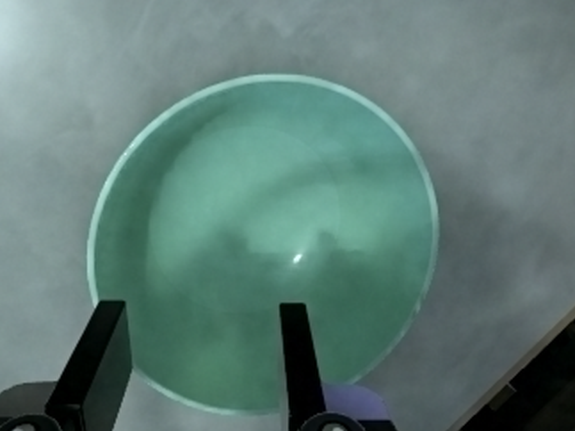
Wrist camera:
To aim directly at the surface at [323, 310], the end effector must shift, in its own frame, down.
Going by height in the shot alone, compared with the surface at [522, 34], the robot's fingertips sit lower.
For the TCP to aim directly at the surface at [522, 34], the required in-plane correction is 169 millimetres right and 71 millimetres up.
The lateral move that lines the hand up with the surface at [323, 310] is 54 millimetres right.
